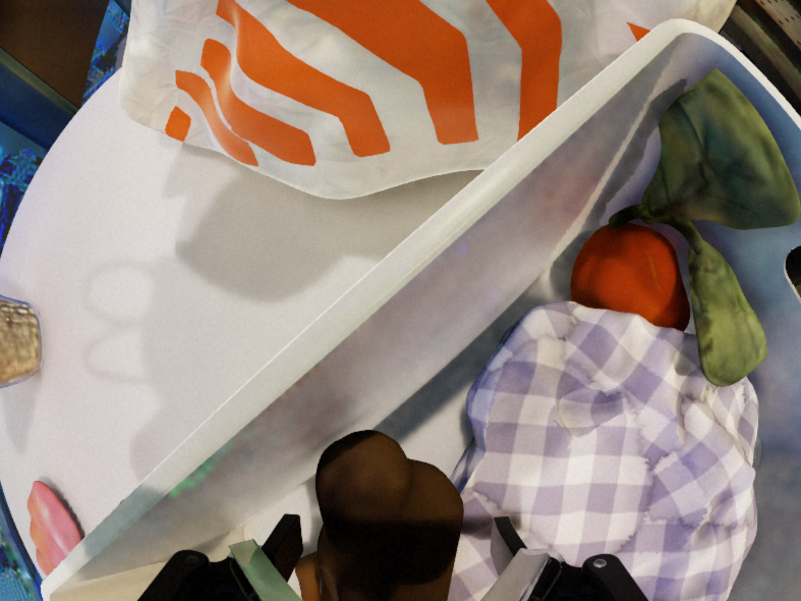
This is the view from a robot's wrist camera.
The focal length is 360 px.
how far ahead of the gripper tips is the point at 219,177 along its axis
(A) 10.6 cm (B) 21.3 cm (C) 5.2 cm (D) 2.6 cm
(A) 10.6 cm
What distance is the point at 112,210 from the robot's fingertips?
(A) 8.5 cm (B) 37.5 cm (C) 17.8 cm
(B) 37.5 cm
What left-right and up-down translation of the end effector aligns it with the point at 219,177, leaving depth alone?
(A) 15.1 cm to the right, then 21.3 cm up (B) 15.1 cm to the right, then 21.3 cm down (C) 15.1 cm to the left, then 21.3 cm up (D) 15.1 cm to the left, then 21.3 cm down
(C) 15.1 cm to the left, then 21.3 cm up
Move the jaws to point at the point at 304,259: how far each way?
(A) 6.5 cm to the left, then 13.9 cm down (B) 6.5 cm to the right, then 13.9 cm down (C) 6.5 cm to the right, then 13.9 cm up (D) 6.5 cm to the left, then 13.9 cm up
(D) 6.5 cm to the left, then 13.9 cm up
